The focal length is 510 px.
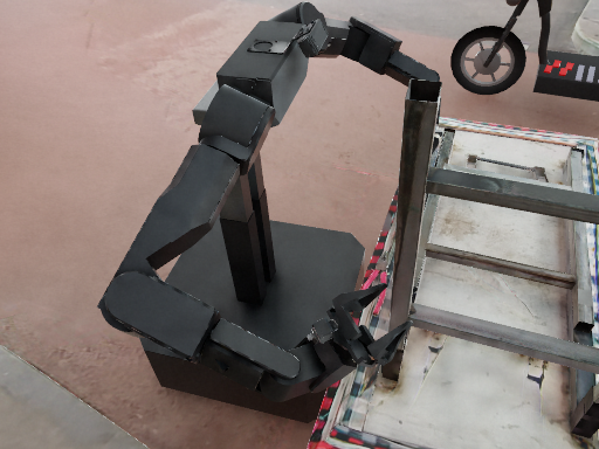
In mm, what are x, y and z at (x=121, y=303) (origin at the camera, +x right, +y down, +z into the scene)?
(-270, 119, 763)

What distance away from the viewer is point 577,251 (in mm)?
1160

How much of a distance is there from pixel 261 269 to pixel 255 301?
0.116 meters

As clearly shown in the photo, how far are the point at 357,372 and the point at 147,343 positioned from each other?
2.372ft

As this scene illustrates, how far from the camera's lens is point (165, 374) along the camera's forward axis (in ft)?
5.025

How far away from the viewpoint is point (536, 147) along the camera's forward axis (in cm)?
155.7

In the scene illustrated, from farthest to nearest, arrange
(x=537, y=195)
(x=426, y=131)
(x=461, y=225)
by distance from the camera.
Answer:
(x=461, y=225), (x=537, y=195), (x=426, y=131)

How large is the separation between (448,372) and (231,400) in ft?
2.492

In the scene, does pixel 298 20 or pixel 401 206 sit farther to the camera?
pixel 298 20

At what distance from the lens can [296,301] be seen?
155.7cm

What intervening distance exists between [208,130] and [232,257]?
596 millimetres

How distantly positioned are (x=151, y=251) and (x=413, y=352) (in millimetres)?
575

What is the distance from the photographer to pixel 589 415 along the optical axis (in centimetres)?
86.2

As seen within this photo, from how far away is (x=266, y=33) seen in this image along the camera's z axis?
3.560ft

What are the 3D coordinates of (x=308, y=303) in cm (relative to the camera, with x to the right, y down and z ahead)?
(2.7, 24.2, 154.8)

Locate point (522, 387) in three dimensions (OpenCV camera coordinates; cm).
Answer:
(43.4, 31.7, 98.2)

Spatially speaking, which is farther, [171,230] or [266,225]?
[266,225]

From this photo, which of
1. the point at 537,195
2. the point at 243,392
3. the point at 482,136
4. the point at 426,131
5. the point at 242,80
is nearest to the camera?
the point at 426,131

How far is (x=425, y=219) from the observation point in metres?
1.261

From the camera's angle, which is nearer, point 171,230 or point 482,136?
point 171,230

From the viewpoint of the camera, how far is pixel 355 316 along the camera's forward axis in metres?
1.118

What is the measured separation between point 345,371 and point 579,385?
480 millimetres

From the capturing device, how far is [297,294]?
1.576m
